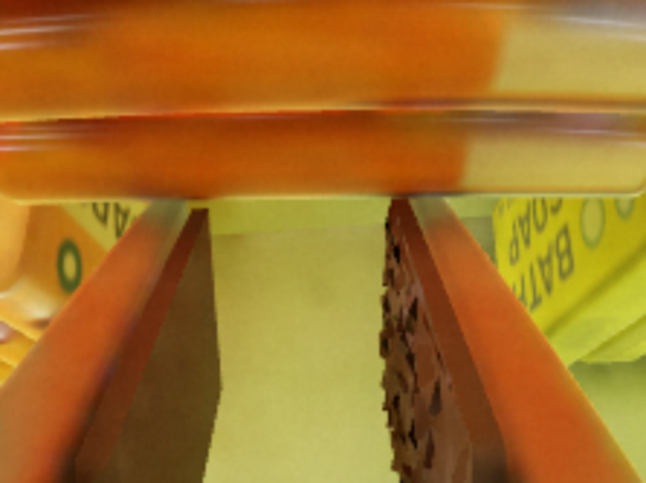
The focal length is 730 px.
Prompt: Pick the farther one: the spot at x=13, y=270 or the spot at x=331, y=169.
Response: the spot at x=13, y=270

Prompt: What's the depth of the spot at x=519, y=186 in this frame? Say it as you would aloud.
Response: seven centimetres

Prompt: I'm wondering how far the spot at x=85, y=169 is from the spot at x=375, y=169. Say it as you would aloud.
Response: three centimetres

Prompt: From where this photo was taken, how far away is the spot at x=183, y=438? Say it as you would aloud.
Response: six centimetres

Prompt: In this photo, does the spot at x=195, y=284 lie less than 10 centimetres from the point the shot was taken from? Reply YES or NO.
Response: YES

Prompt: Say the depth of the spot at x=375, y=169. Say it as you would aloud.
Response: seven centimetres

